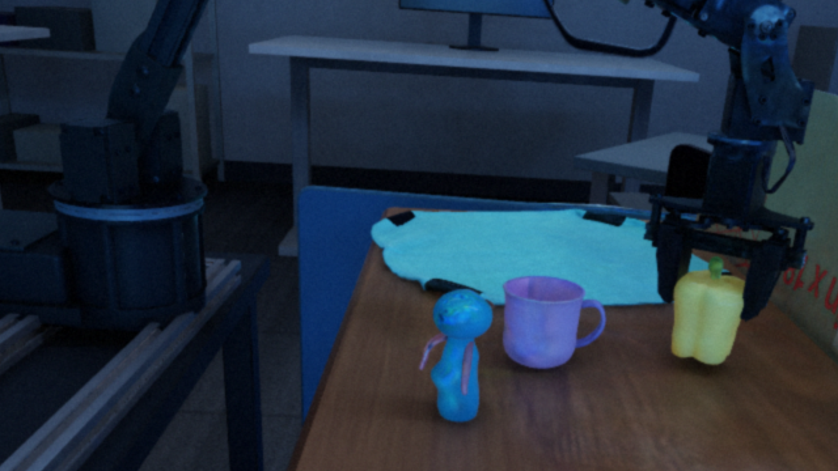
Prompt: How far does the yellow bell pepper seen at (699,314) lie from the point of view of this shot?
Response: 51.6 cm.

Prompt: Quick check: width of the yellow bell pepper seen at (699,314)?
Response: 4.1 cm.

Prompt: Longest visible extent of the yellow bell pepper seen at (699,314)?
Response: 6.7 cm.

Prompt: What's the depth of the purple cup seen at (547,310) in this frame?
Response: 49.9 cm.

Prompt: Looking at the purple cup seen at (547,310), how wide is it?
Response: 6.4 cm.

